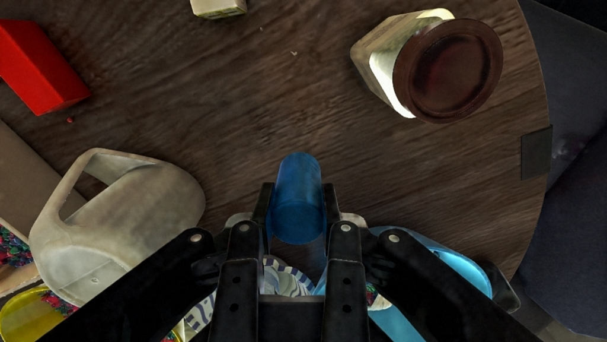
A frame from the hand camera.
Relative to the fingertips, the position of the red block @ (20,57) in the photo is higher.
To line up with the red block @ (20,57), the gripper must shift left.
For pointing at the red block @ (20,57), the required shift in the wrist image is up.
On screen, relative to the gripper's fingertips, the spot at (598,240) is lower.
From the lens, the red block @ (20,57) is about 175 millimetres away.
